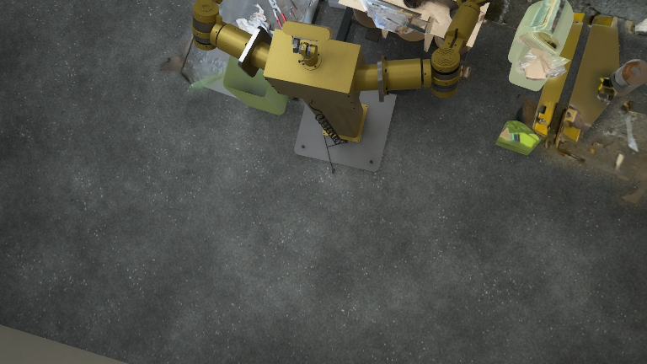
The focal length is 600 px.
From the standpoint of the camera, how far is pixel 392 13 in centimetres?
266.3

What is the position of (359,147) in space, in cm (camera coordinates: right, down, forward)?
(17.9, -17.5, 299.4)

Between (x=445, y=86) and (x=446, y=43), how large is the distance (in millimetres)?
144

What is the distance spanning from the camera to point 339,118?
100.07 inches

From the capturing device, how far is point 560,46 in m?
2.63

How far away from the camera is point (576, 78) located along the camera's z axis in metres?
2.87

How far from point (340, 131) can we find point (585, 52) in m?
1.22

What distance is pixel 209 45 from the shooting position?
7.327ft

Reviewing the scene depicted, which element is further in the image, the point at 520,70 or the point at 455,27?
the point at 520,70

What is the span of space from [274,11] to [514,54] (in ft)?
4.07

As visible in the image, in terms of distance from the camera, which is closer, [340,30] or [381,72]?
[381,72]

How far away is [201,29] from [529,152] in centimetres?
160.8

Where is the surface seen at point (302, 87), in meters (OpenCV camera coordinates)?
(-0.075, -0.330, 2.083)

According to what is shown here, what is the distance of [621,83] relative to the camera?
269.8 cm

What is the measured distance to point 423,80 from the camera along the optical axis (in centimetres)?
205.5

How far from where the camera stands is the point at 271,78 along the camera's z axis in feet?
6.78
